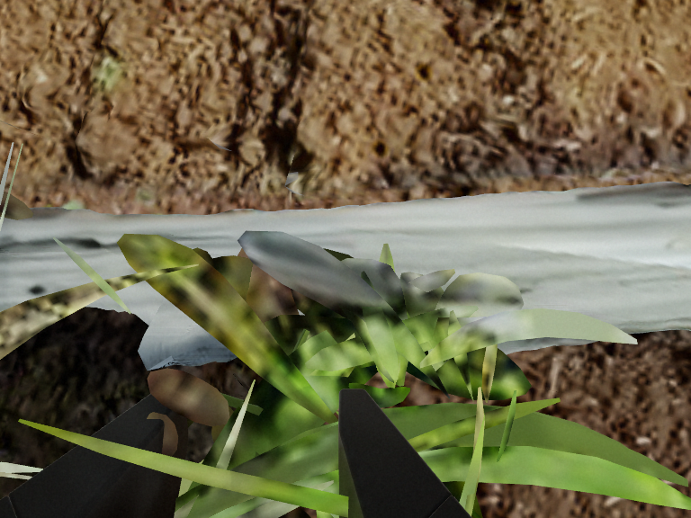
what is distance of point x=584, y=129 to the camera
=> 8.6 inches
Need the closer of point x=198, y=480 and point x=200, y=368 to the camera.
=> Point x=198, y=480
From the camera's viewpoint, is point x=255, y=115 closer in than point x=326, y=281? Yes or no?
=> No
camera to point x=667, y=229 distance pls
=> 7.7 inches
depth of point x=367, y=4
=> 9.0 inches
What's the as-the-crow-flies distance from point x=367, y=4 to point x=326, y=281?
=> 5.5 inches
